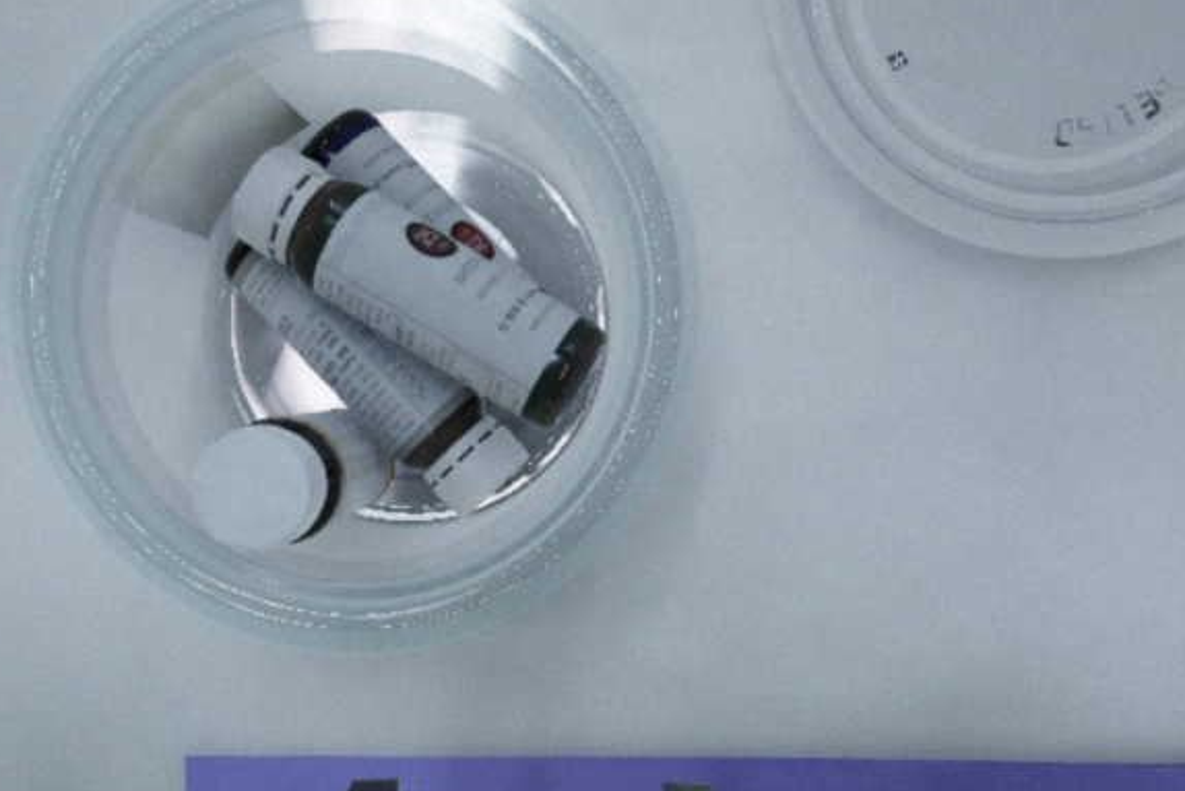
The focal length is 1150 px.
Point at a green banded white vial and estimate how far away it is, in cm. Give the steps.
Position in the image: (529, 352)
Edges: (300, 216), (581, 385)
Apparent span = √((581 − 300)² + (385 − 216)²) = 328 px
Real span ≈ 6.5 cm
Depth = focal length × real span / apparent span = 1150 × 6.5 / 328 = 22.8 cm
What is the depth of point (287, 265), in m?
0.237
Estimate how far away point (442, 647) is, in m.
0.279
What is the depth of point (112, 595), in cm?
28.2
